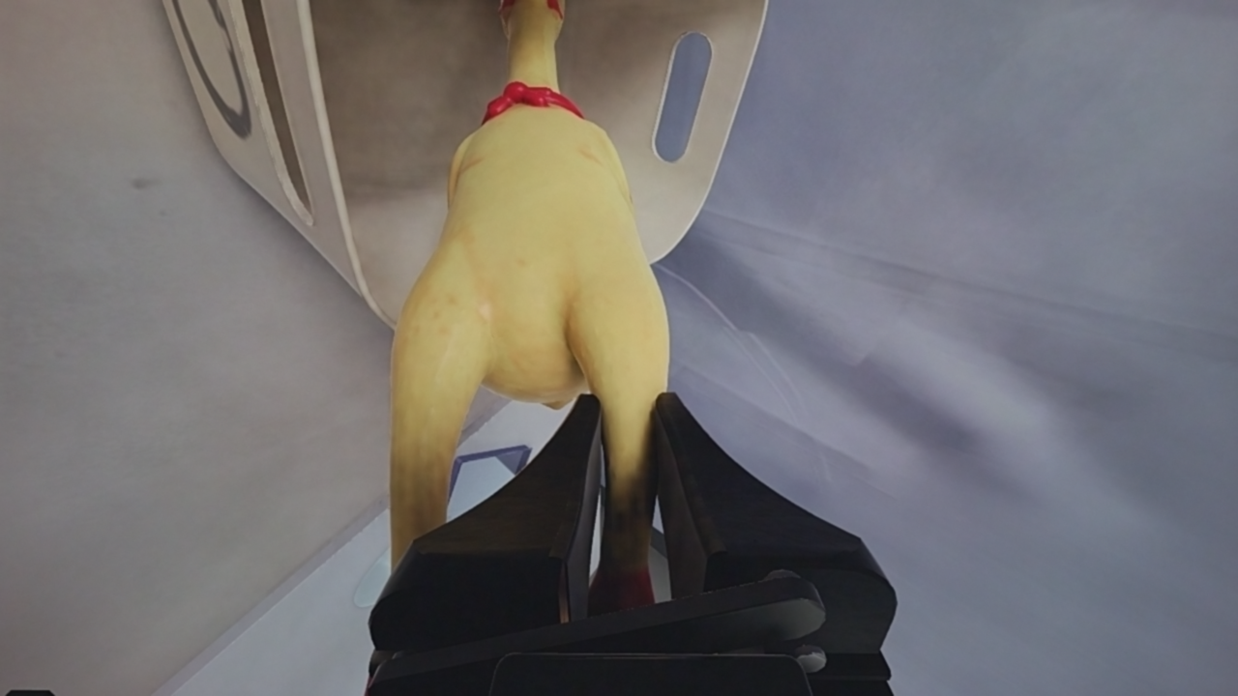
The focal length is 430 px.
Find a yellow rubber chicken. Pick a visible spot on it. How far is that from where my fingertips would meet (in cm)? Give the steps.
Where the fingertips would meet: pixel (628, 423), depth ≈ 12.4 cm
Yellow rubber chicken: pixel (487, 297), depth ≈ 13.3 cm
Forward = object depth - fingertip depth = 13.3 - 12.4 = 0.9 cm
Right of the fingertips ≈ -4.3 cm
Down from the fingertips ≈ -3.7 cm
Total distance = √(forward² + right² + down²) = √(0.9² + (-4.3)² + (-3.7)²) = 5.7 cm
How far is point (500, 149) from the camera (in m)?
0.156
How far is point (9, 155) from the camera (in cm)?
15.8
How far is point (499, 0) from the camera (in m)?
0.266
